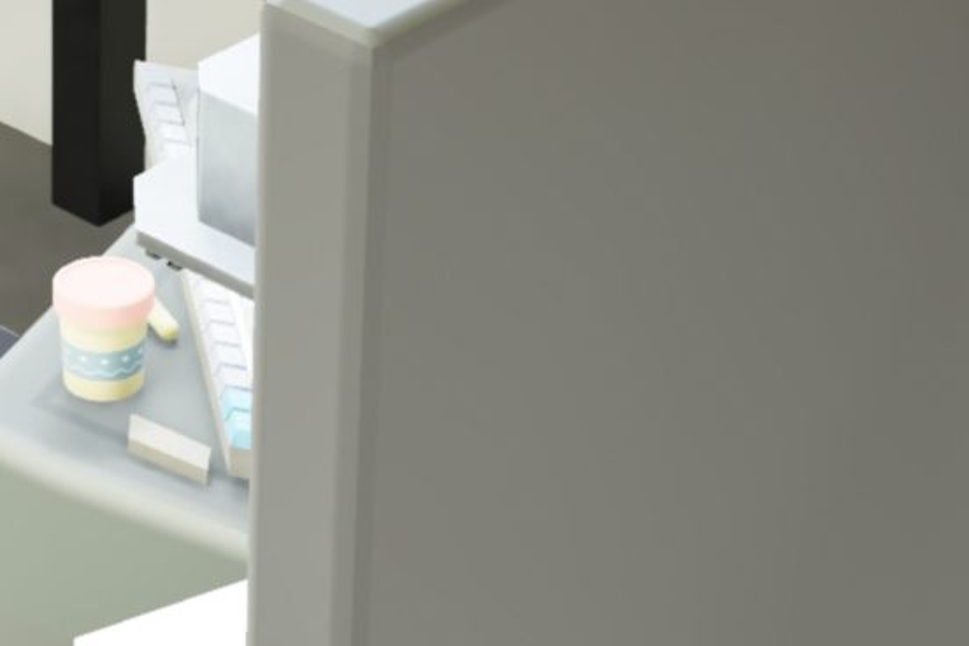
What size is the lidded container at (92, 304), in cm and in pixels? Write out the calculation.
True size ~ 6.5 cm
Opposite edges: (103, 256), (103, 399)
Size in pixels = 399 - 256 = 143 px
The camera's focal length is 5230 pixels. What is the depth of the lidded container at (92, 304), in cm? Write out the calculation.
Distance from the camera = focal length * true size / size in pixels = 5230 * 6.5 / 143 = 237.7 cm
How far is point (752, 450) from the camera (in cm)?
102.9
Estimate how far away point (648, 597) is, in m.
1.02
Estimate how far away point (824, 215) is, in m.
1.02
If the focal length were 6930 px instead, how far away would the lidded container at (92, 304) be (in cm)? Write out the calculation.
Distance from the camera = focal length * true size / size in pixels = 6930 * 6.5 / 143 = 315.0 cm
